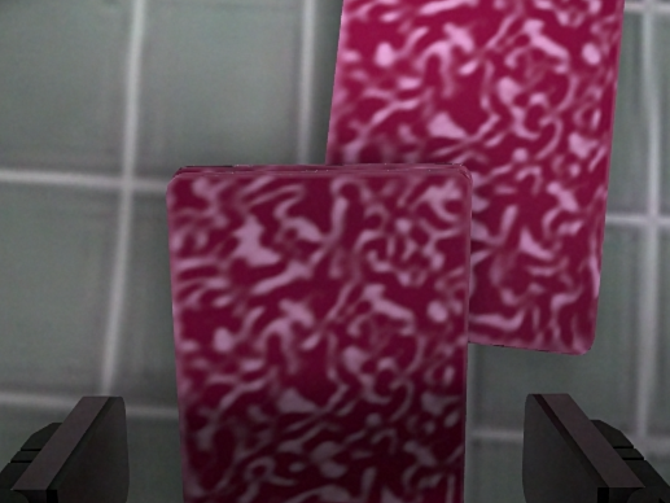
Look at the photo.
point x=257, y=170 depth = 5.7 inches.
d(point x=477, y=73, point x=389, y=241) = 1.6 inches.
point x=477, y=73 camera range = 6.1 inches.
point x=579, y=348 depth estimate = 6.1 inches.
point x=384, y=189 z distance from camera = 5.7 inches.
point x=182, y=326 depth (from camera) = 5.9 inches.
point x=242, y=239 camera range = 5.7 inches.
